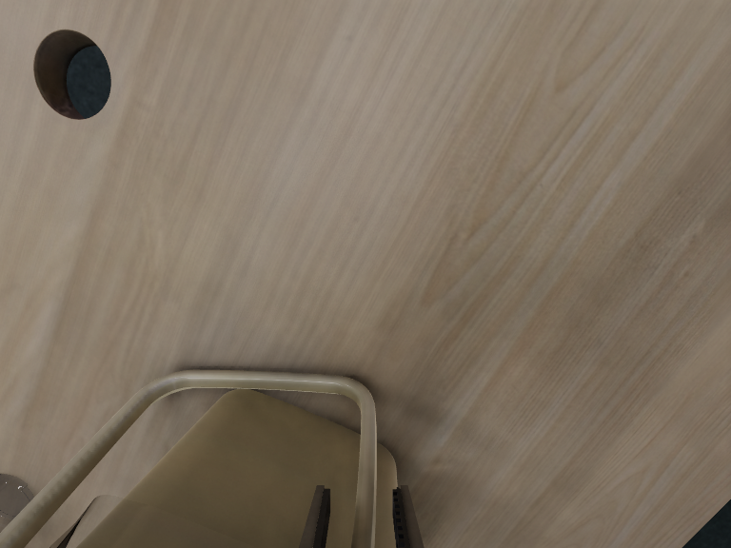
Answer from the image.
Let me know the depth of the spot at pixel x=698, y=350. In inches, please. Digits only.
8
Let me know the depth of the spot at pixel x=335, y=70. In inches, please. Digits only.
8
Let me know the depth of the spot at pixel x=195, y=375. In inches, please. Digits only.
9
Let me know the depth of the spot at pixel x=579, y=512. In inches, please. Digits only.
10
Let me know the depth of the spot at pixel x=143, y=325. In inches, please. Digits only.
9
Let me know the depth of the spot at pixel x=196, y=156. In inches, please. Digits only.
8
